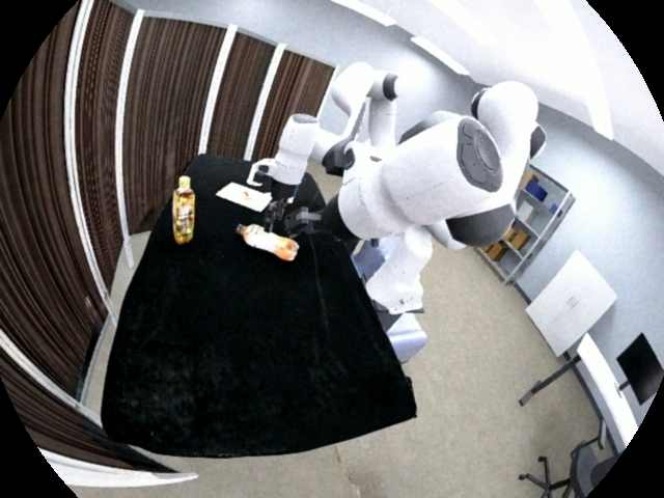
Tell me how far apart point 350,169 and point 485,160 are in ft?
0.544

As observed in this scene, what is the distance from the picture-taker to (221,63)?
0.942 m

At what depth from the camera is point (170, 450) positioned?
257 millimetres

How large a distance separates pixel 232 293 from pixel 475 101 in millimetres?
790

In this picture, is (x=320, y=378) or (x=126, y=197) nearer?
(x=320, y=378)

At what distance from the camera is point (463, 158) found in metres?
0.159

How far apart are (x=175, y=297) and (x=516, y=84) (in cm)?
88.6

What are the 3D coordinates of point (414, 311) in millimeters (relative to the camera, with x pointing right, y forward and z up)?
(284, 791, -216)

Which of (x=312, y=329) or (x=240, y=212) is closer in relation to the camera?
(x=312, y=329)

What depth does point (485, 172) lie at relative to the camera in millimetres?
161

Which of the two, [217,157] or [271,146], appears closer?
[217,157]

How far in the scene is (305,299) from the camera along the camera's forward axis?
0.678 m

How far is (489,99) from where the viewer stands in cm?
31.3

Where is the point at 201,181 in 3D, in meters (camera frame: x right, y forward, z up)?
(-0.590, 0.973, 0.308)

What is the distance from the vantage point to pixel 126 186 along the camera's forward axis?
38.16 inches

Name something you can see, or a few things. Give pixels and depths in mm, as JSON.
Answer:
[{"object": "yellow drink bottle", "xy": [181, 196], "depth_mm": 561}]

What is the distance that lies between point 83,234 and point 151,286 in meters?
0.454

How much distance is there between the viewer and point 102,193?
71.3 centimetres
